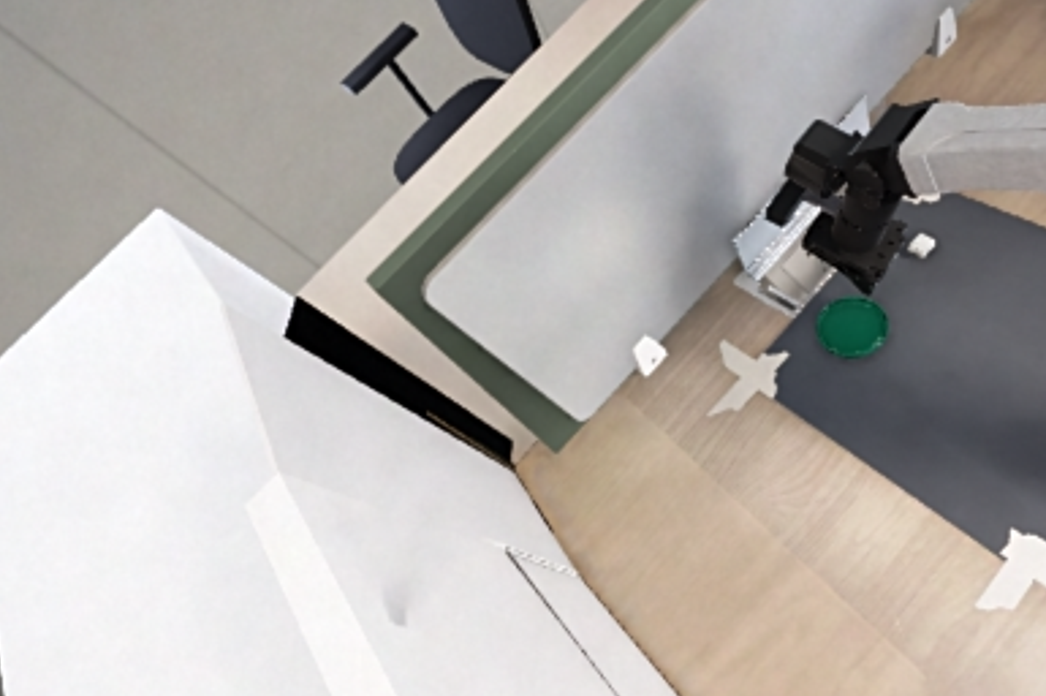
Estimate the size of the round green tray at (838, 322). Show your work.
Actual span ≈ 9.2 cm
Edge pixels: (820, 343), (882, 312)
Span in pixels = √((882 − 820)² + (343 − 312)²) = 69 px
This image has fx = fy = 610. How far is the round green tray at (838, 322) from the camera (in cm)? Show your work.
Distance from the camera = focal length × actual span / span in pixels = 610 × 9.2 / 69 = 81.3 cm
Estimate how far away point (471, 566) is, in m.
0.535
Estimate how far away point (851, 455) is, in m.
0.764
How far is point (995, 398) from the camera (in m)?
0.734
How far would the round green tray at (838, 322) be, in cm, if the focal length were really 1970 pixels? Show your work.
Distance from the camera = focal length × actual span / span in pixels = 1970 × 9.2 / 69 = 262.7 cm
